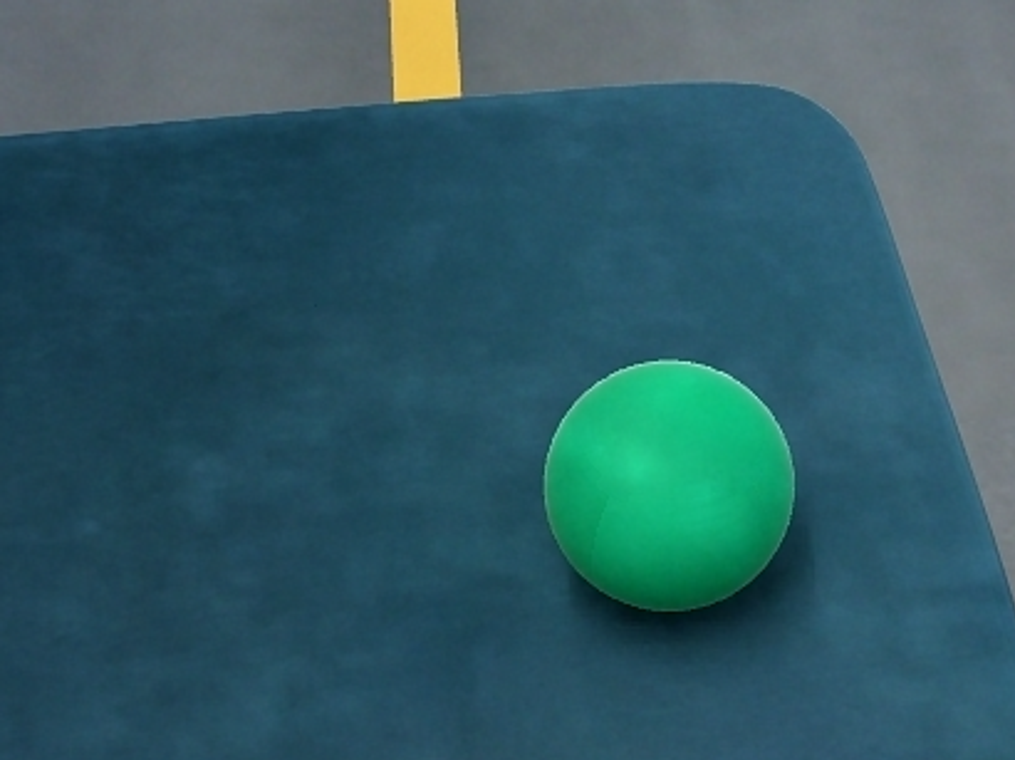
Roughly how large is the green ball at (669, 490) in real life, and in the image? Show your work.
Actual span: about 6.3 cm
Endpoints: (669, 361), (669, 611)
Apparent span = 611 - 361 = 250 px
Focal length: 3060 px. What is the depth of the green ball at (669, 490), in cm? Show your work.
Depth = focal length * actual span / apparent span = 3060 * 6.3 / 250 = 77.1 cm
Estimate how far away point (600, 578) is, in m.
0.764
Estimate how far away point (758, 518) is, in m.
0.756
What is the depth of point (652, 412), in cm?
75.3
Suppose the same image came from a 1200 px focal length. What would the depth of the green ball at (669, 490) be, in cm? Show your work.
Depth = focal length * actual span / apparent span = 1200 * 6.3 / 250 = 30.2 cm
